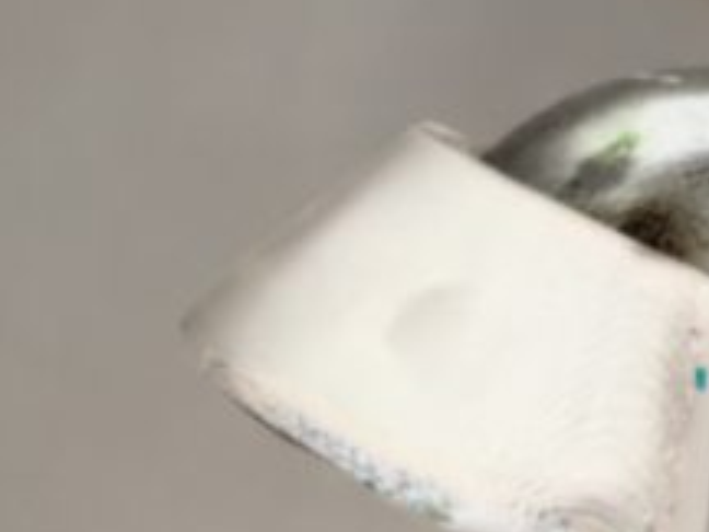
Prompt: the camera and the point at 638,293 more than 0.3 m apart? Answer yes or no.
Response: yes

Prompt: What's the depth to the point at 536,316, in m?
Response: 0.480 m

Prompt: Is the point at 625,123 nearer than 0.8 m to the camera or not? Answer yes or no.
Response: yes

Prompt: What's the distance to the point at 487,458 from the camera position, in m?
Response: 0.478 m

